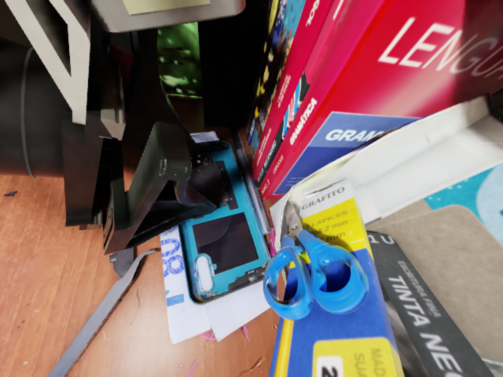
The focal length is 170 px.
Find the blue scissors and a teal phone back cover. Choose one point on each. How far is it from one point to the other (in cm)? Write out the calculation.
Blue scissors: pixel (295, 306), depth ≈ 8.0 cm
Teal phone back cover: pixel (240, 240), depth ≈ 17.2 cm
Offset in the image plane ≈ 3.1 cm
Depth offset = 17.2 - 8.0 = 9.2 cm
Total distance = sqrt(offset in the image plane^2 + depth offset^2) = sqrt(3.1^2 + 9.2^2) = 9.7 cm
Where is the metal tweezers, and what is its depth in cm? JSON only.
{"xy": [78, 348], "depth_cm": 11.8}
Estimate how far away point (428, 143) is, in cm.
12.2
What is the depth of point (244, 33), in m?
0.147
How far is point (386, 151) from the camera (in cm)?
12.7
